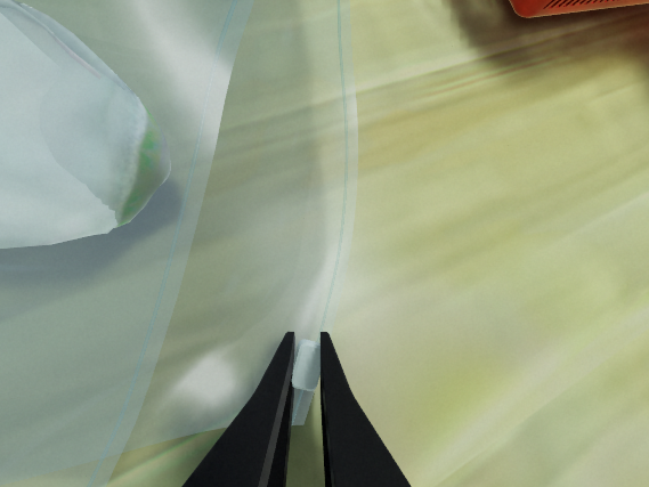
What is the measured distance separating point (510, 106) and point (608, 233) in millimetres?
113

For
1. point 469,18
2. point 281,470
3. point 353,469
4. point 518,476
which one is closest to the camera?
point 353,469

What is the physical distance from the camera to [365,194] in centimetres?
15.5

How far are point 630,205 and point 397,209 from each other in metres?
0.19

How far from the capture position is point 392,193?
159mm

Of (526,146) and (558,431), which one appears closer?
(558,431)

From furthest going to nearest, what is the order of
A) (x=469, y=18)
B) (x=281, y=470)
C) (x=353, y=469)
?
(x=469, y=18)
(x=281, y=470)
(x=353, y=469)

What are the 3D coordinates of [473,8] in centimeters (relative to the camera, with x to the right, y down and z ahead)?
(11.4, -17.8, 20.8)

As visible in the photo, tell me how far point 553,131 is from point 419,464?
240 millimetres

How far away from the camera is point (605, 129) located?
8.20 inches

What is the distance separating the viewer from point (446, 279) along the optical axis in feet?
0.50

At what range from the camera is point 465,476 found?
0.13 metres

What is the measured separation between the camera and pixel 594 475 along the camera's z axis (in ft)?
0.48

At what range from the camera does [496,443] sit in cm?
13.8

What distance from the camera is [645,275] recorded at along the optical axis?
185 millimetres

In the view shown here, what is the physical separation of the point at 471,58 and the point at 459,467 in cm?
26.3

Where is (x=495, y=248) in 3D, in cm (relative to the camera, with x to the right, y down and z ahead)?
(10.9, 0.4, 16.5)

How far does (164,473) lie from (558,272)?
24.7 centimetres

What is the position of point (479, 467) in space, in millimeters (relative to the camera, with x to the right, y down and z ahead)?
(83, 121, 133)

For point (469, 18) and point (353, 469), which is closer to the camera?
point (353, 469)

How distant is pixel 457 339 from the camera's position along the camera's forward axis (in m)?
0.15

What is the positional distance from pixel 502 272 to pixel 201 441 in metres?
0.19

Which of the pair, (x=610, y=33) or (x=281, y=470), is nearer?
(x=281, y=470)
